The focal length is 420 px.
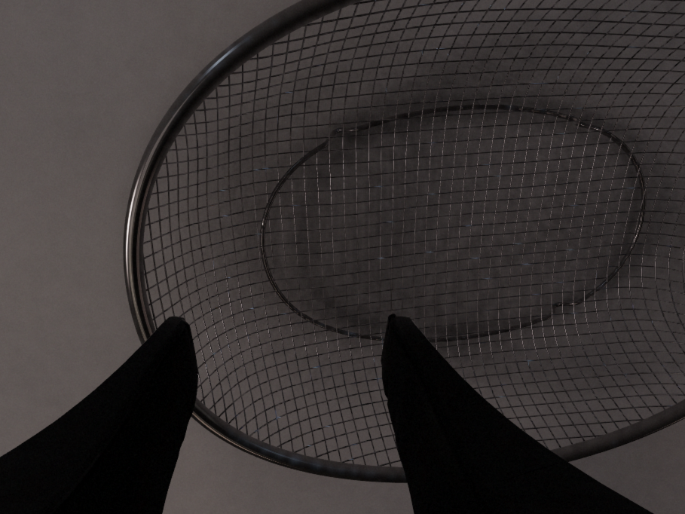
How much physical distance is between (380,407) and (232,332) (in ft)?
0.35

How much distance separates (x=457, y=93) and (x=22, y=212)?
22.3 cm

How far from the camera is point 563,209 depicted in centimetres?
25.3

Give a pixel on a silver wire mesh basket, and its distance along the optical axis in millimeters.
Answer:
(313, 6), 133 millimeters

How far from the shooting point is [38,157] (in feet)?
0.61

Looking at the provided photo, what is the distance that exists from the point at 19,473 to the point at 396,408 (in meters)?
0.08

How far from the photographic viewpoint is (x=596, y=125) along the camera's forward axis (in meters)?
0.24

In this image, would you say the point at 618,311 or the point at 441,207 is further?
the point at 618,311

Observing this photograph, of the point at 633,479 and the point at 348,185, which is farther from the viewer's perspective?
the point at 633,479

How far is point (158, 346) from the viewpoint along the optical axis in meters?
0.09

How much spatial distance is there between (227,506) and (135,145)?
229 mm

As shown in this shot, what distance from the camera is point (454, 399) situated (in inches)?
3.23

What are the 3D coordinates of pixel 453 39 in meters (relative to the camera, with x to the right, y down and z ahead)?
(0.052, -0.104, 0.214)

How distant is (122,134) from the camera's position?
0.19 meters

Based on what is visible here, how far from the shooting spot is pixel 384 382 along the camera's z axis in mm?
119

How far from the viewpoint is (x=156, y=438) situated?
87mm

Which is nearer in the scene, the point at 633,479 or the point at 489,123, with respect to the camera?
the point at 489,123

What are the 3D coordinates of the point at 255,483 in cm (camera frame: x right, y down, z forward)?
(-5.7, 14.7, 26.4)
